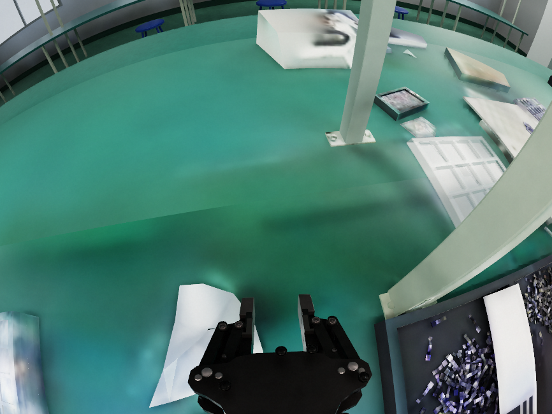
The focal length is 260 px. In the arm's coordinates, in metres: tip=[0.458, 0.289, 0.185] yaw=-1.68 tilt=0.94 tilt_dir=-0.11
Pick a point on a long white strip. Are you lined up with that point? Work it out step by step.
Long white strip: pixel (514, 317)
Spot straight below the gripper: (277, 326)
Gap right in the picture ≈ 0.334 m
Gap up in the picture ≈ -0.056 m (measured parallel to the ground, though from here the point appears above the landing spot)
Picture right, in the arm's axes = (cos(yaw), sin(yaw)) = (cos(-1.68), sin(-1.68)) = (-0.109, -0.994)
Picture up, in the arm's axes = (-sin(yaw), cos(yaw)) = (0.994, -0.109)
Move = gap right × picture right + gap up × picture up = 0.334 × (-0.109, -0.994) + (-0.056) × (0.994, -0.109) = (-0.092, -0.326) m
Target = tip + move = (0.458, 0.289) + (-0.092, -0.326) = (0.366, -0.037) m
Distance to move = √((-0.092)² + (-0.326)²) = 0.339 m
Lined up (within 0.02 m)? 0.339 ≥ 0.02, so no
